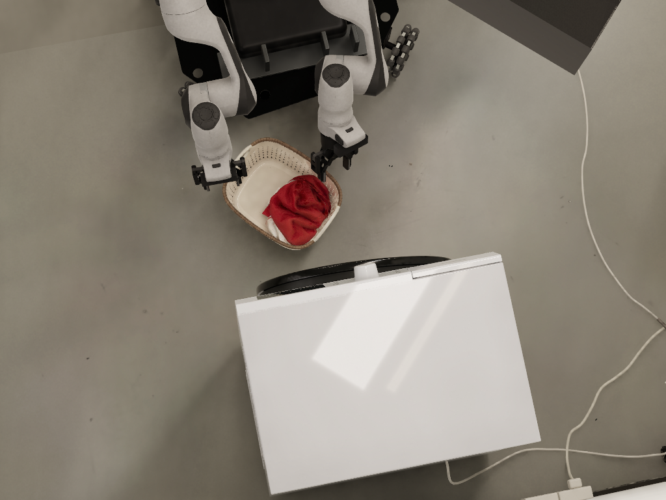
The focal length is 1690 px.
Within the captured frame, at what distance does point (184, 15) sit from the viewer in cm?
401.8

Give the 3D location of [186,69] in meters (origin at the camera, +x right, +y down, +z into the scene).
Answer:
(-0.388, -0.476, 4.484)

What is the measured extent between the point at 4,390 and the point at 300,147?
1026 mm

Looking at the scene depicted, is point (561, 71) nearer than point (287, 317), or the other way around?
point (287, 317)

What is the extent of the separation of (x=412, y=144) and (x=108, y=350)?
99.4cm

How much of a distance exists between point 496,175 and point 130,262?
102.3cm

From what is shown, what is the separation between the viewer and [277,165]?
461.0 centimetres

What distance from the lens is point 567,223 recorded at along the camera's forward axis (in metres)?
4.620

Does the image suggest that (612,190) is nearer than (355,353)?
No

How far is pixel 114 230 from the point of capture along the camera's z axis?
14.987ft

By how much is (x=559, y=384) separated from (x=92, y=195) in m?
1.357

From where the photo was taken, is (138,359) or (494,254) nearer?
(494,254)

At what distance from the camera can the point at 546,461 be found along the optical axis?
4511 mm

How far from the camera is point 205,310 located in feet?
14.901

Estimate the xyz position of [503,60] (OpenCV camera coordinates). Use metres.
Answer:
(0.471, -0.525, 4.689)

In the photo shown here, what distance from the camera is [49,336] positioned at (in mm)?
4514

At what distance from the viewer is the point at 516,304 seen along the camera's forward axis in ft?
15.018
